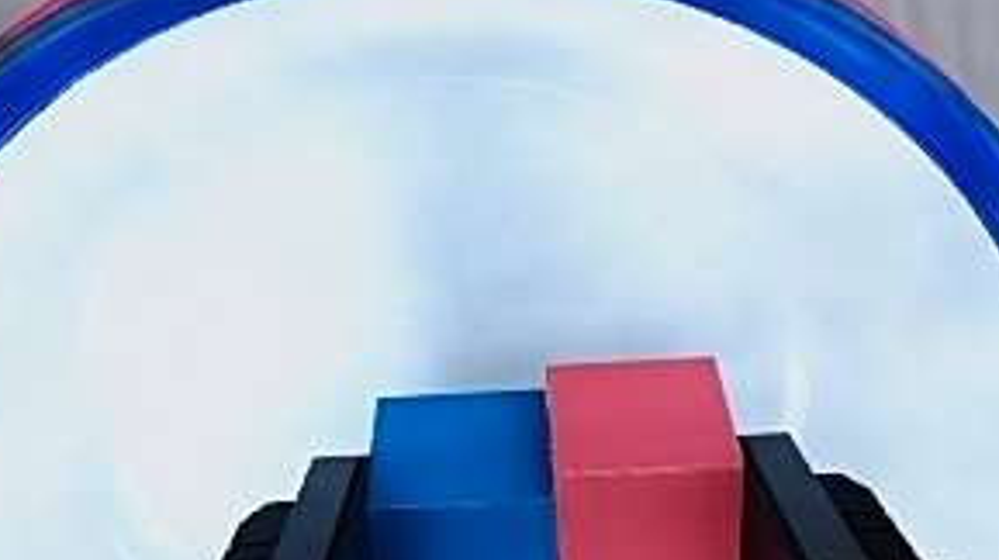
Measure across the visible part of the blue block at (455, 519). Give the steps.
Real size ~ 2.0 cm
Edges: (370, 524), (556, 514)
Size in the image = sqrt((556 - 370)**2 + (524 - 514)**2) = 186 px
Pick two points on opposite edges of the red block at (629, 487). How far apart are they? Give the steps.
Real size ~ 2.0 cm
Edges: (553, 491), (742, 482)
Size in the image = sqrt((742 - 553)**2 + (491 - 482)**2) = 189 px
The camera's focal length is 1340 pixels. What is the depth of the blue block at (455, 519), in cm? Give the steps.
Distance = focal length * real size / size in the image = 1340 * 2.0 / 186 = 14.4 cm
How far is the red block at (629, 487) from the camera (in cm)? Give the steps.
Distance = focal length * real size / size in the image = 1340 * 2.0 / 189 = 14.2 cm
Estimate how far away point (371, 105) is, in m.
0.155
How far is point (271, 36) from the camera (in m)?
0.134
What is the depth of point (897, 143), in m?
0.133
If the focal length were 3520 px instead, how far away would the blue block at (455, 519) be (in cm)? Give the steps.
Distance = focal length * real size / size in the image = 3520 * 2.0 / 186 = 37.8 cm
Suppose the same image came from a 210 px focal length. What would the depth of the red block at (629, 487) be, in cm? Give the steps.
Distance = focal length * real size / size in the image = 210 * 2.0 / 189 = 2.2 cm
